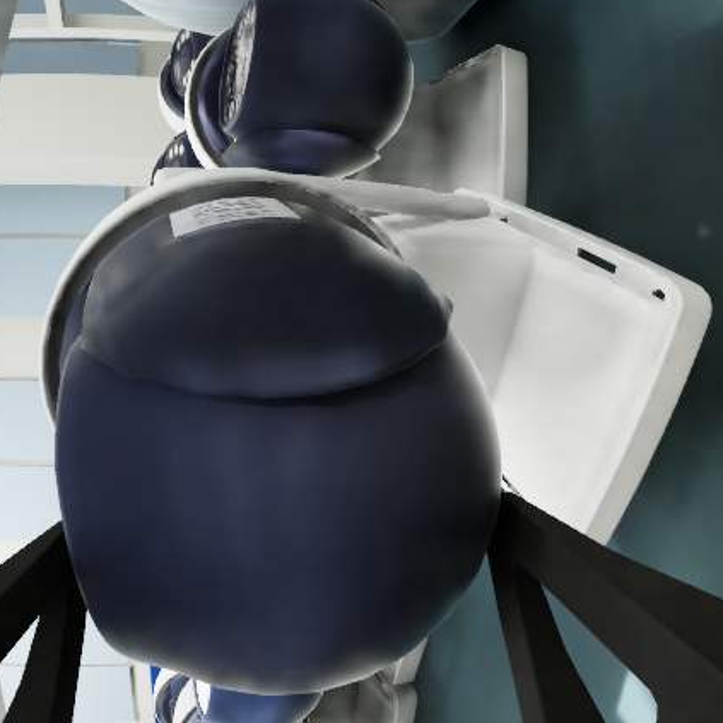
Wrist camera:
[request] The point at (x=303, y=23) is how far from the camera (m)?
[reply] That's 0.209 metres.
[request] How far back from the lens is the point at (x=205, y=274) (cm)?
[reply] The camera is 8.9 centimetres from the point at (x=205, y=274).
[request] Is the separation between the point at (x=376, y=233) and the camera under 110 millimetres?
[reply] no
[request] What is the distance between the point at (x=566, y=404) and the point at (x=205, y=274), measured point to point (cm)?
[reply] Just about 14.4 centimetres.
